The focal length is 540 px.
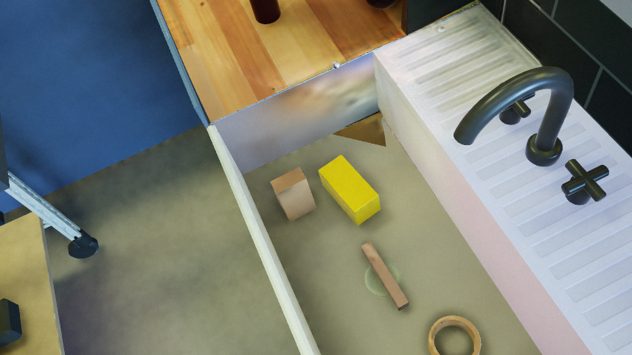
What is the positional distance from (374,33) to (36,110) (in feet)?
2.439

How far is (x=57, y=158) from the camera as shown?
1.099 m

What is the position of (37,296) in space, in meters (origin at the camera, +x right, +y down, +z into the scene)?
(-0.430, 0.184, 0.843)

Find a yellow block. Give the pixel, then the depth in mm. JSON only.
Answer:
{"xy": [367, 202], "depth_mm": 488}

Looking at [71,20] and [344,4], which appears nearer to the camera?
[344,4]

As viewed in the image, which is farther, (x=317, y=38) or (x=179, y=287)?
(x=179, y=287)

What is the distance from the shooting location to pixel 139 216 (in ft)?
3.597

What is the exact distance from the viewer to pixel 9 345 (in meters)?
0.809

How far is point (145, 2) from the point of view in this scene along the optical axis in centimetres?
88.9

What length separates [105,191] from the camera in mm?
1142

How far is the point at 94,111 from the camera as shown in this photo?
1046 mm

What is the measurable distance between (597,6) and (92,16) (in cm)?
76.4

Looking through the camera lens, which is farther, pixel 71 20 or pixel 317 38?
pixel 71 20

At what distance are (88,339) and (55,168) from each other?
1.194 feet

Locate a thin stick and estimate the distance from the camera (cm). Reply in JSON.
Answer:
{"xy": [394, 294], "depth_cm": 46.0}

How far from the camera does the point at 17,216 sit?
1147 mm

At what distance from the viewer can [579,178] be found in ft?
1.211

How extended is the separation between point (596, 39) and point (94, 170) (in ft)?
3.428

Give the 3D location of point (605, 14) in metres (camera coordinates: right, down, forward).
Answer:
(0.197, -0.111, 0.358)
